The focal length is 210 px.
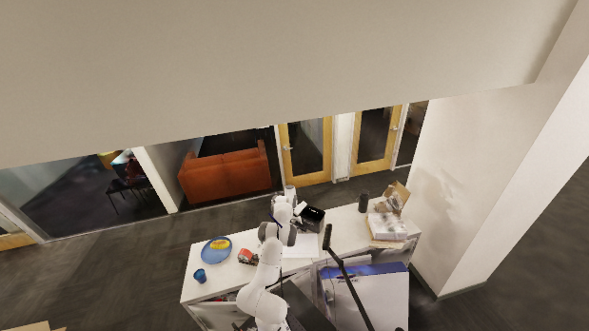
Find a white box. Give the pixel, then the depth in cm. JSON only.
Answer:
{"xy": [378, 224], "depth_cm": 158.4}

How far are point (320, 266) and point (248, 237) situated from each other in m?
0.630

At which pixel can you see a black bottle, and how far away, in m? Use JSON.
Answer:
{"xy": [365, 200], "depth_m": 1.765}

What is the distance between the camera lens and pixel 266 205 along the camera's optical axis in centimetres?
354.1

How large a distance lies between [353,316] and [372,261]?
1.427ft

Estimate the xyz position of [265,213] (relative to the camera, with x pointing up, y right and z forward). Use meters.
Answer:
(-0.822, -0.469, 3.392)

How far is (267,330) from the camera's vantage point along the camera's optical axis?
1.007 metres

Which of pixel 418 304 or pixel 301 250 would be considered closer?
pixel 301 250

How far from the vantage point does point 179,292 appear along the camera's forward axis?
242.6 centimetres

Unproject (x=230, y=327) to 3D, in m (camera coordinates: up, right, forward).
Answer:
(-1.273, -0.494, 1.583)

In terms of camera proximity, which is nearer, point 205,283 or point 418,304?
point 205,283

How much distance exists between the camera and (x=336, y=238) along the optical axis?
5.447ft

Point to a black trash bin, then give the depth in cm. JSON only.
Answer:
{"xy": [313, 227], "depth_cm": 168.7}

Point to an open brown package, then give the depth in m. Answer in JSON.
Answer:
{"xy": [395, 190], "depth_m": 1.790}

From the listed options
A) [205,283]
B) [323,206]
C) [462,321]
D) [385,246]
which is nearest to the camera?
[205,283]

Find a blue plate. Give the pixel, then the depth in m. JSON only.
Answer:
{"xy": [221, 255], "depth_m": 1.608}

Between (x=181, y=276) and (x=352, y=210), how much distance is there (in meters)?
2.314

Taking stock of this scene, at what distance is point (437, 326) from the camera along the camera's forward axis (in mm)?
1958

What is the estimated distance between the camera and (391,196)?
5.827ft

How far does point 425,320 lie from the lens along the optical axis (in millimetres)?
2010

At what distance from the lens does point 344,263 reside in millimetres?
1580

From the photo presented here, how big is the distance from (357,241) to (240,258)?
909 millimetres
